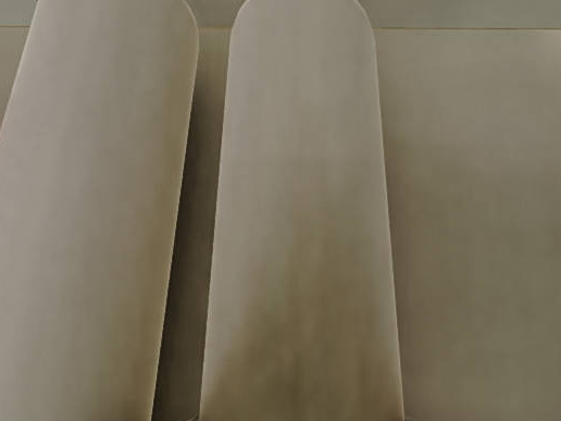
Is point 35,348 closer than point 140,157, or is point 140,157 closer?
point 35,348

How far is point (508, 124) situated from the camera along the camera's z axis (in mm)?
190

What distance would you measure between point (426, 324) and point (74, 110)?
15.3cm

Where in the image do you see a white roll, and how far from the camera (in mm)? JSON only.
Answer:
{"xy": [309, 88], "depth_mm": 128}

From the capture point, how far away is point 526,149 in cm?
18.4

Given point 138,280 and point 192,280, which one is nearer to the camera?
point 138,280

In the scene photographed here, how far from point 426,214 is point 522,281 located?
0.167 ft

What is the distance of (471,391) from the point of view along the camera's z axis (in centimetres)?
14.6

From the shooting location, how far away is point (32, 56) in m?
0.147

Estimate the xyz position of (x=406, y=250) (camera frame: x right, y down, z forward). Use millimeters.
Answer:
(57, 19, 170)

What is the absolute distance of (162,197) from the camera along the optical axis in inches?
5.76

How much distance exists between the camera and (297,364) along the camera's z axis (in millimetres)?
93

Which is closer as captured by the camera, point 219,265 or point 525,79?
point 219,265

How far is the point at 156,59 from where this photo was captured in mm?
156

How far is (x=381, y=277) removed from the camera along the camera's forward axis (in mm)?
111

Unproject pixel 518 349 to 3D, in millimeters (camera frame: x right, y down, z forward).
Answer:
(100, 59, 150)

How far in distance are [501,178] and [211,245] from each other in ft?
0.464

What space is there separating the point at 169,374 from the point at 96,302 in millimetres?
58
